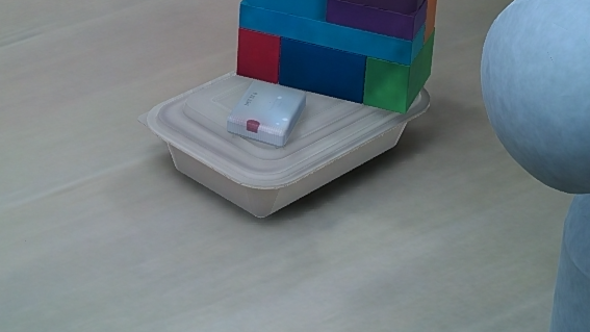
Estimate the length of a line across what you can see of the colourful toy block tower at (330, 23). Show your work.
Real span ≈ 13.7 cm
Endpoints: (239, 16), (434, 32)
Span in the image = √((434 - 239)² + (32 - 16)²) = 196 px
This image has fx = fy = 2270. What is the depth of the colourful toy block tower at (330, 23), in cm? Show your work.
Depth = focal length · real span / span in the image = 2270 · 13.7 / 196 = 158.7 cm
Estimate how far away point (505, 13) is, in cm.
103.8
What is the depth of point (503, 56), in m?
1.028
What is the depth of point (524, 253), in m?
1.531
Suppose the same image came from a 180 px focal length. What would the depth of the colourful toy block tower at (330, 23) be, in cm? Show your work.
Depth = focal length · real span / span in the image = 180 · 13.7 / 196 = 12.6 cm
